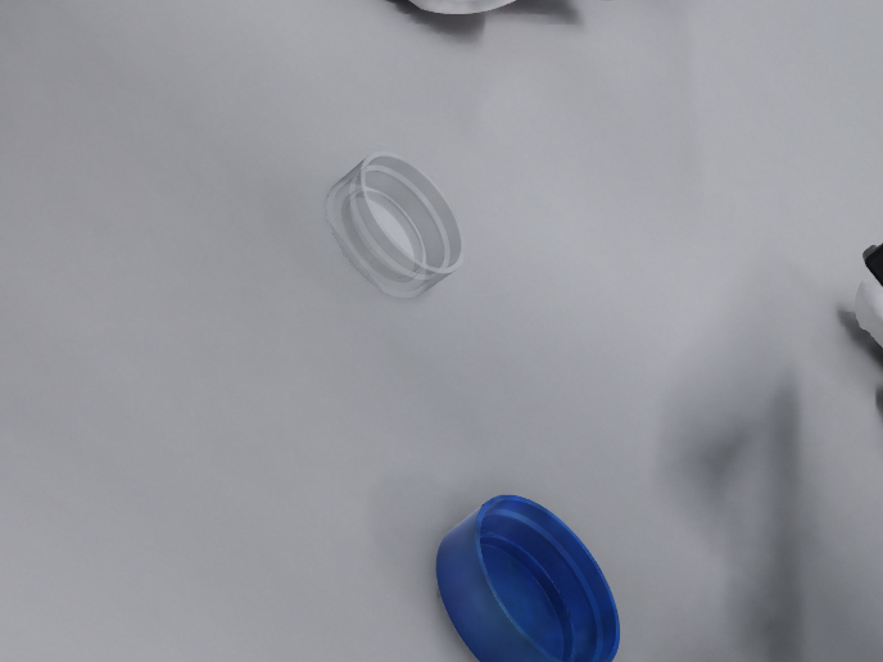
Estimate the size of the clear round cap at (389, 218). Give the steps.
Actual size ~ 3.0 cm
Opposite edges: (352, 169), (437, 282)
Size in the image = sqrt((437 - 352)**2 + (282 - 169)**2) = 141 px
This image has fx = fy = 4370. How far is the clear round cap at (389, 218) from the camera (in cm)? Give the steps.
Distance = focal length * actual size / size in the image = 4370 * 3.0 / 141 = 93.0 cm
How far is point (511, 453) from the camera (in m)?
0.921
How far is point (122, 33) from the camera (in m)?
0.899
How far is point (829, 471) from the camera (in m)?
1.018
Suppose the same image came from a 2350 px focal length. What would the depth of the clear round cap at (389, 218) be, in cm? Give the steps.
Distance = focal length * actual size / size in the image = 2350 * 3.0 / 141 = 50.0 cm
